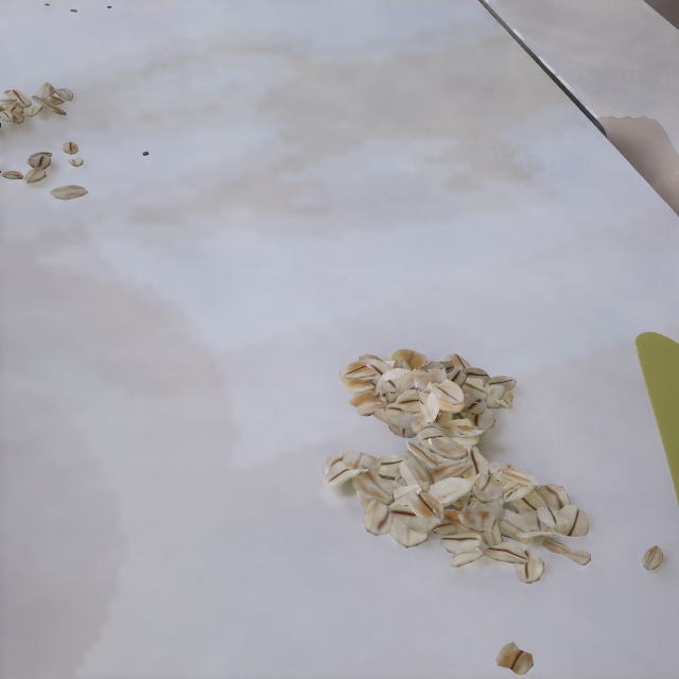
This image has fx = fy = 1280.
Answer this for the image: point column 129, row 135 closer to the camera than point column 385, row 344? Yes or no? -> No
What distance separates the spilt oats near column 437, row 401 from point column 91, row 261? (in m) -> 0.093
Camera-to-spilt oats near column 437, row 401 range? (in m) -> 0.265
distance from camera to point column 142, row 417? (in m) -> 0.258
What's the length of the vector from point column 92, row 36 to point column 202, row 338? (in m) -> 0.179
